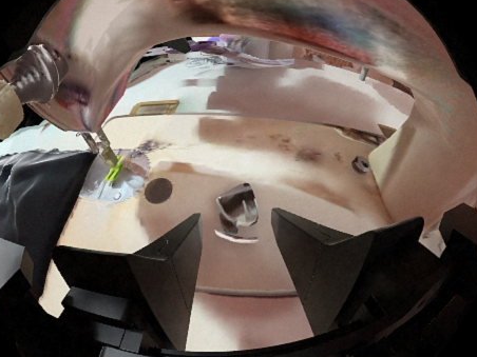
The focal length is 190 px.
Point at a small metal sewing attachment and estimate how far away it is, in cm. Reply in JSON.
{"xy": [233, 214], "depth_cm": 13.2}
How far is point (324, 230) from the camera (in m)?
0.066
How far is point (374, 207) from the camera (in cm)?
14.0
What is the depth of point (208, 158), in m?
0.171
